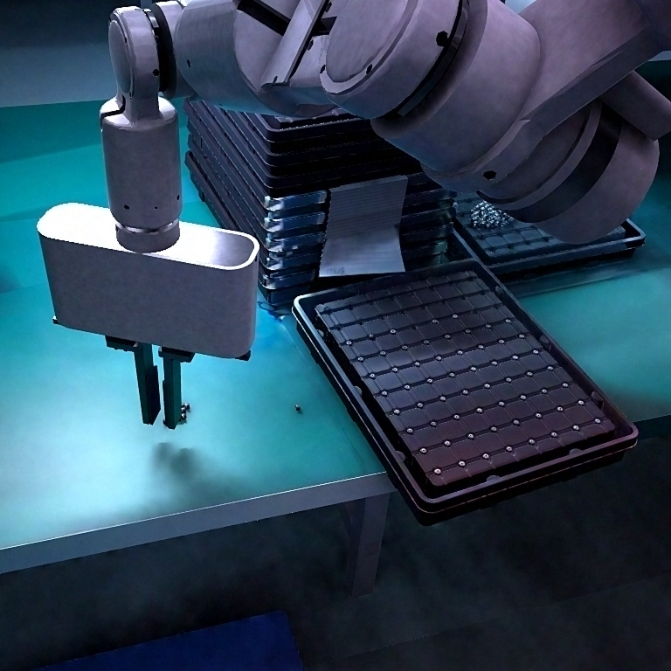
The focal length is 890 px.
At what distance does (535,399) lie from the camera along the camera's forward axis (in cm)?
80.9

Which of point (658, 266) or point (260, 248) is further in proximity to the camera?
point (658, 266)

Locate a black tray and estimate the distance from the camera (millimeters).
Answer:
[331, 311], 888 millimeters

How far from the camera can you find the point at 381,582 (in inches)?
59.44

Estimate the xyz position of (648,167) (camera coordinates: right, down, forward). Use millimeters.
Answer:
(135, -72, 381)

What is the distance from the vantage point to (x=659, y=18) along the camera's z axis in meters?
0.294

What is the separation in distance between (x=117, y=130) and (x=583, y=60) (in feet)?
1.116

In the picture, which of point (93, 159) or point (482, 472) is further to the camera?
point (93, 159)

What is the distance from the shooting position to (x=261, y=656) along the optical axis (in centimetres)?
128.3

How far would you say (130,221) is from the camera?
613 millimetres

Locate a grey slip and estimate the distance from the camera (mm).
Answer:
(350, 238), 914 mm

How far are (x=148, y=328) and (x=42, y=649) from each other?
0.906m

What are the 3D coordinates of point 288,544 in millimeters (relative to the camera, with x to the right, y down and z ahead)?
(-82, 367, 1554)

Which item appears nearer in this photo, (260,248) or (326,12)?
(326,12)

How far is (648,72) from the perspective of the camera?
1484mm

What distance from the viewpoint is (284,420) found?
0.816 m

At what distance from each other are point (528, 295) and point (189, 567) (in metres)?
0.820

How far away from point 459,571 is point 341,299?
31.08 inches

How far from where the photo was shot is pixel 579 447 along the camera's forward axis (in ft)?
2.561
